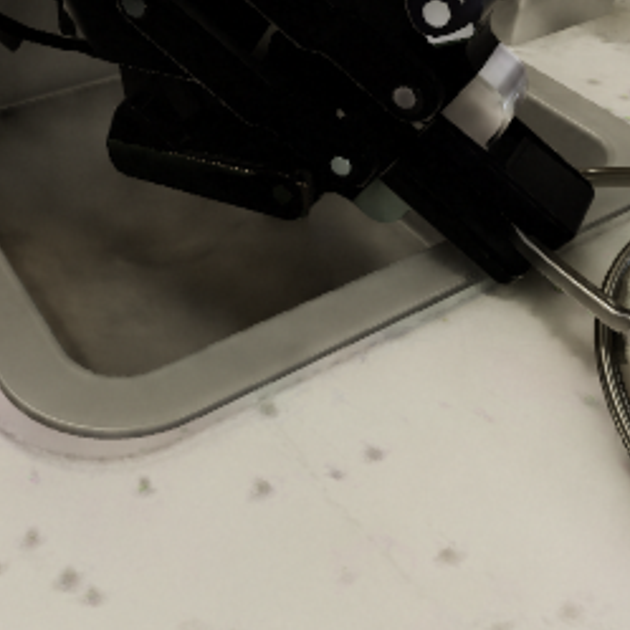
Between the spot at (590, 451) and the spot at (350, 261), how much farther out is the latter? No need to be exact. 0.13 m
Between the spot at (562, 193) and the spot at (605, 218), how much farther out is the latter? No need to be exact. 0.04 m
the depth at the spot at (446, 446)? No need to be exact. 0.17 m
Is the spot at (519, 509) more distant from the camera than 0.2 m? No
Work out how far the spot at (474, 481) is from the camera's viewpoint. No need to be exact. 0.17 m
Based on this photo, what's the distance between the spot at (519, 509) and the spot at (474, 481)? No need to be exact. 0.01 m
